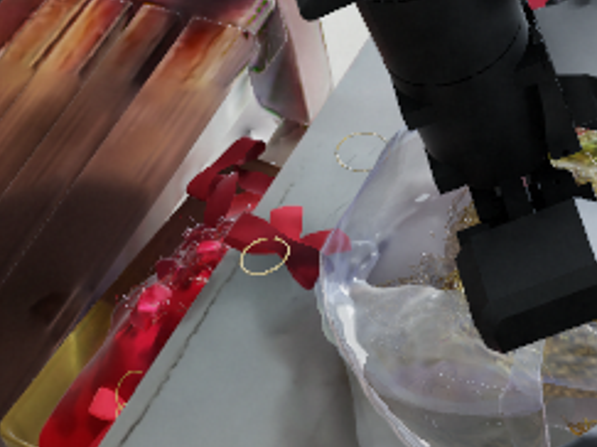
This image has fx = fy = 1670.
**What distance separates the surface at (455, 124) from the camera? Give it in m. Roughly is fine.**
Approximately 0.6 m

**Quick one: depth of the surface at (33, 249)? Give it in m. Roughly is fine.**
Approximately 1.3 m

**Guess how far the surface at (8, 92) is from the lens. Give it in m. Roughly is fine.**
Approximately 1.4 m

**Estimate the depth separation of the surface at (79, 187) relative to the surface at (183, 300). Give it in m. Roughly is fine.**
Approximately 0.2 m

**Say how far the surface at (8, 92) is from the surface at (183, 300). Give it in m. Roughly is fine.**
Approximately 0.4 m

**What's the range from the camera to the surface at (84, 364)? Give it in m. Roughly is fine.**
Approximately 1.2 m

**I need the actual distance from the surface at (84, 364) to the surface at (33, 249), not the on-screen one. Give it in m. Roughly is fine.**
Approximately 0.1 m

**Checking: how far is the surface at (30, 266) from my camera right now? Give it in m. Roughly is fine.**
Approximately 1.3 m

